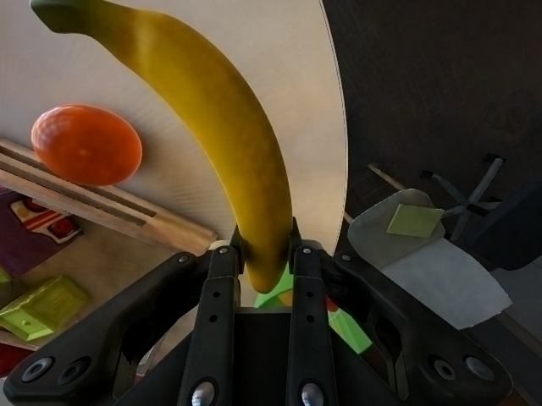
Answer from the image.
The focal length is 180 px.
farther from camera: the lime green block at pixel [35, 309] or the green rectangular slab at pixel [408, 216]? the green rectangular slab
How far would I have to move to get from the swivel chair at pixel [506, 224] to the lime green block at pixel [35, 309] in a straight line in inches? 66.0 inches
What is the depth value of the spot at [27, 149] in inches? 7.9 inches
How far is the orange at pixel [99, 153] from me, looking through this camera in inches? 5.7 inches
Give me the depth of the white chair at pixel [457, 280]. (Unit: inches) 34.5 inches
